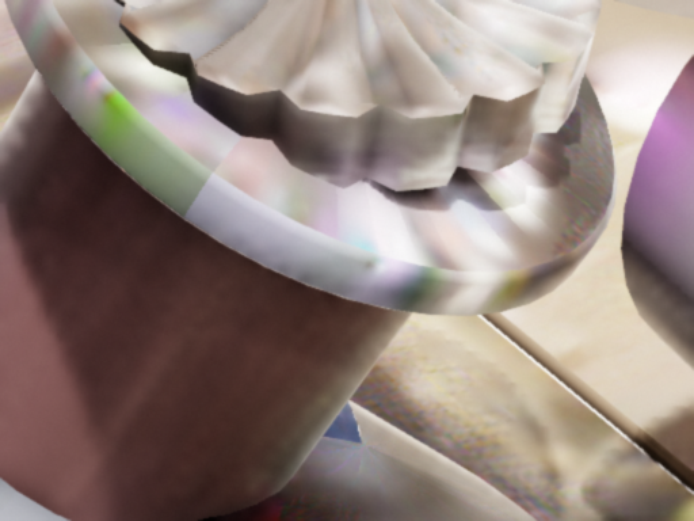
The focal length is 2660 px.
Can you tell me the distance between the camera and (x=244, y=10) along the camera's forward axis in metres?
0.585

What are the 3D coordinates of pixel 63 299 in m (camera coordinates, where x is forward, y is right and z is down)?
(0.614, -0.066, 0.009)

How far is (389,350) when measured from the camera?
0.795m

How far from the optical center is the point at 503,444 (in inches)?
29.70

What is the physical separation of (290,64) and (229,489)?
12.3cm

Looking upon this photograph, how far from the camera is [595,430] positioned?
0.755 m

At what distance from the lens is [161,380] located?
61.6cm

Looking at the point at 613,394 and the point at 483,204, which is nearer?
the point at 483,204

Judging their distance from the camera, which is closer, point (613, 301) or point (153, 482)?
point (153, 482)

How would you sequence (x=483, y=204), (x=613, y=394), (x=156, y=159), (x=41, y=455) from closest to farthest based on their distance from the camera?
(x=156, y=159) < (x=483, y=204) < (x=41, y=455) < (x=613, y=394)

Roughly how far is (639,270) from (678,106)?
0.149 ft

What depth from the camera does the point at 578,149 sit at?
2.080ft

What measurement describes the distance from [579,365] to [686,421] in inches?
1.60

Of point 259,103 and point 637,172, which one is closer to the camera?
point 259,103

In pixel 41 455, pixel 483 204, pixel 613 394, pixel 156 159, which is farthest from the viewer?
pixel 613 394

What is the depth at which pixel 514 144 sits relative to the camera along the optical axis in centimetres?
58.6

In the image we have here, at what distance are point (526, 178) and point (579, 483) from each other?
150 millimetres

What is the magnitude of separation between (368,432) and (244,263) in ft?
0.490

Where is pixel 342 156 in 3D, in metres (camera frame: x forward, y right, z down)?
(0.568, -0.001, -0.022)

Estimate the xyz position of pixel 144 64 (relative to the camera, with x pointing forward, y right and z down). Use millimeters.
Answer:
(570, -43, -42)

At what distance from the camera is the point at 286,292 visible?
599 mm

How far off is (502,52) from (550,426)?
20.0cm

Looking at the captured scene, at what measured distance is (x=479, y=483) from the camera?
2.410 ft
